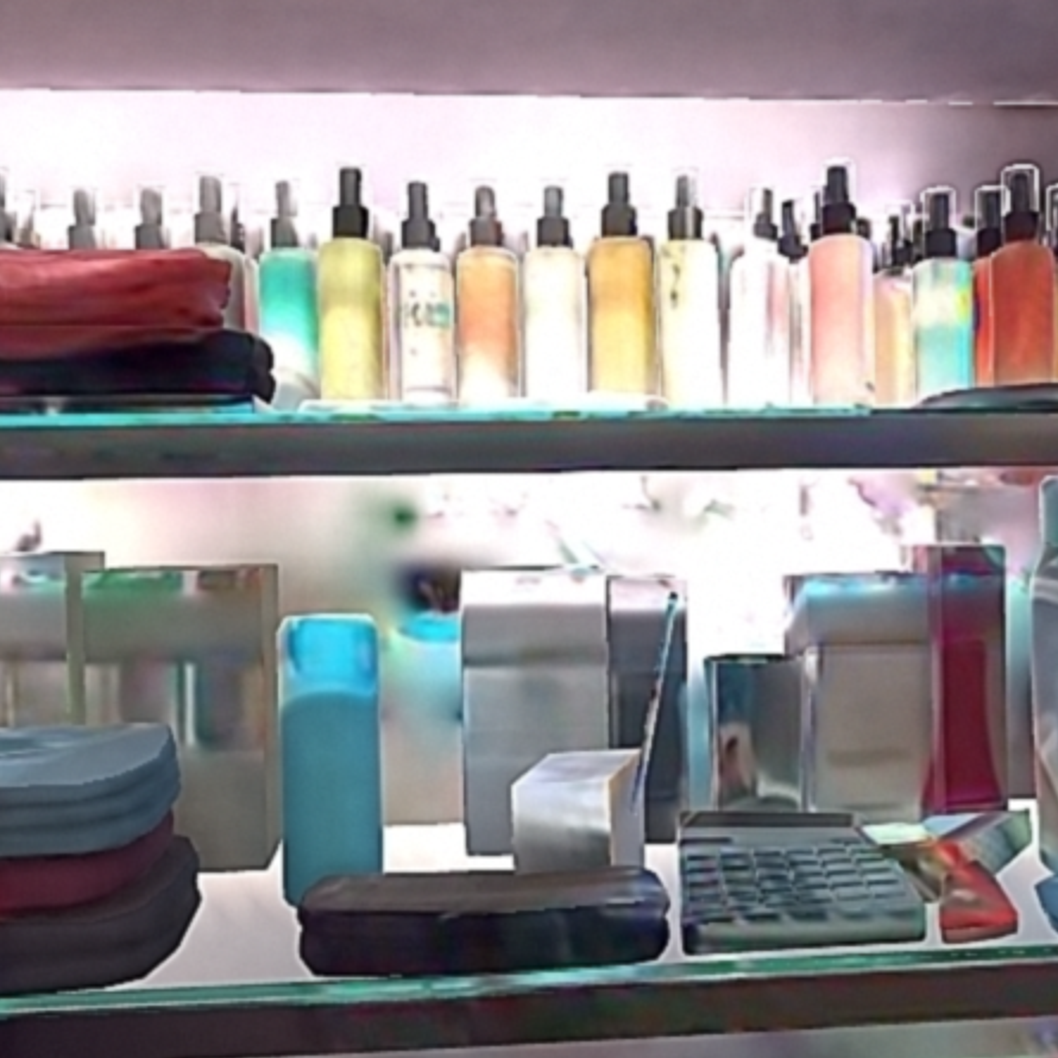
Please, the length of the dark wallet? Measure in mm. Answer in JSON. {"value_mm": 170}
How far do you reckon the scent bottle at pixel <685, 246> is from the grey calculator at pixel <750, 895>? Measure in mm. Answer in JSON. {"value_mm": 386}
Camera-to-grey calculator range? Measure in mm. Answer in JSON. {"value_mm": 640}
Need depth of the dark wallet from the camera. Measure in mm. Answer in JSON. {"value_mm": 601}
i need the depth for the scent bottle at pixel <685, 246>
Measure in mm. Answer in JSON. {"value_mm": 785}
